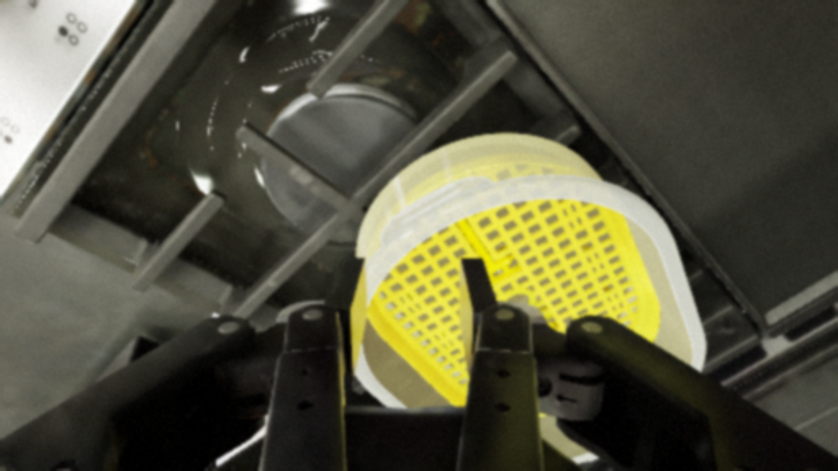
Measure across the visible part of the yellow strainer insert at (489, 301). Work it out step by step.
Real size ≈ 16.4 cm
Edge pixels: (383, 338), (637, 252)
Size in the image = sqrt((637 - 383)^2 + (338 - 252)^2) = 268 px
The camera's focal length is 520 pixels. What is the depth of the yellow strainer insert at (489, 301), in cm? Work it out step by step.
Depth = focal length * real size / size in the image = 520 * 16.4 / 268 = 31.8 cm
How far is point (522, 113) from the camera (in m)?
0.352
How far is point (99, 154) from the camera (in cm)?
25.1
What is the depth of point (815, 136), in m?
0.319
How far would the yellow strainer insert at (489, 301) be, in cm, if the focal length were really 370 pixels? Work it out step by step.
Depth = focal length * real size / size in the image = 370 * 16.4 / 268 = 22.6 cm
